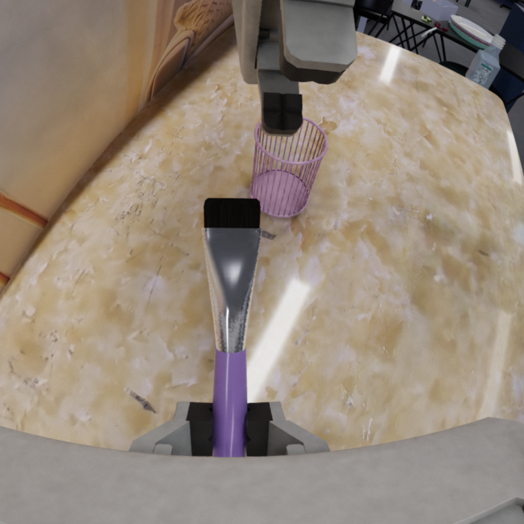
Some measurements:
How far across, left or right, is the pink ribbed holder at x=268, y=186 from the jaws (inches)?
right 2.0

Please tell me the depth of the pink ribbed holder as seen from the camera. Give it in inches.
16.3

